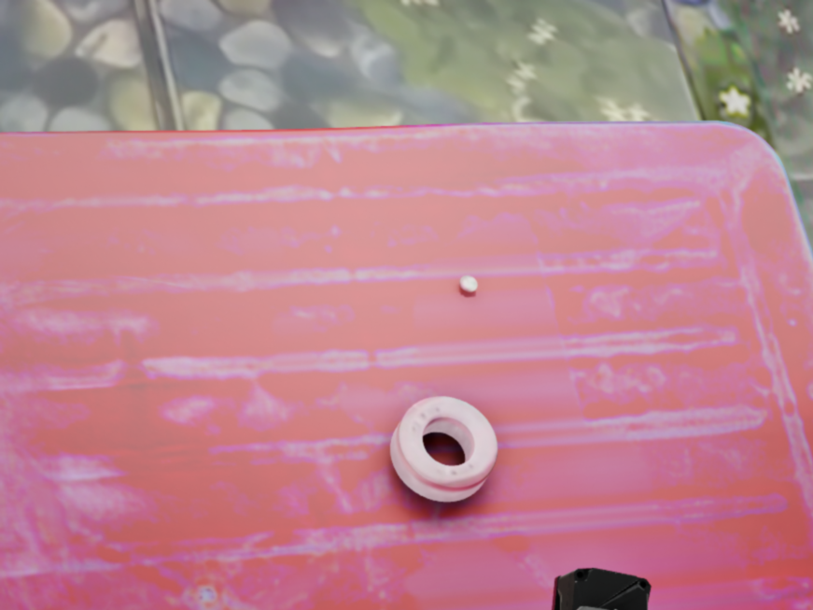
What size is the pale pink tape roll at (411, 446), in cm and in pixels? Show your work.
Real span ≈ 4.2 cm
Edge pixels: (400, 420), (487, 478)
Span in the image = √((487 − 400)² + (478 − 420)²) = 105 px
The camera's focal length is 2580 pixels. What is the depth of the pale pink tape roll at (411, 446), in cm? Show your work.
Distance = focal length × real span ÷ span in the image = 2580 × 4.2 ÷ 105 = 103.2 cm
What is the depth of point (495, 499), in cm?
106.3
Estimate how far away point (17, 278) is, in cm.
104.6
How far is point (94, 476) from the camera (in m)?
1.013
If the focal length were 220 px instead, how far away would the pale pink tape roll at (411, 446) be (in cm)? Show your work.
Distance = focal length × real span ÷ span in the image = 220 × 4.2 ÷ 105 = 8.8 cm
